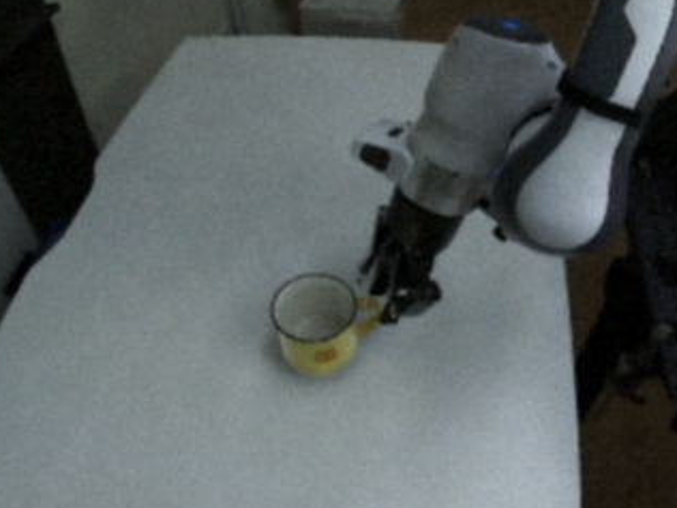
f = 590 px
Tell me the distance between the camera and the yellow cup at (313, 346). around 63.6 cm
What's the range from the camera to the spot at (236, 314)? around 76.2 cm
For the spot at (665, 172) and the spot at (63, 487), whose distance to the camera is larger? the spot at (665, 172)
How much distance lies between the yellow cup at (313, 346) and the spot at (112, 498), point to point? around 29.1 cm
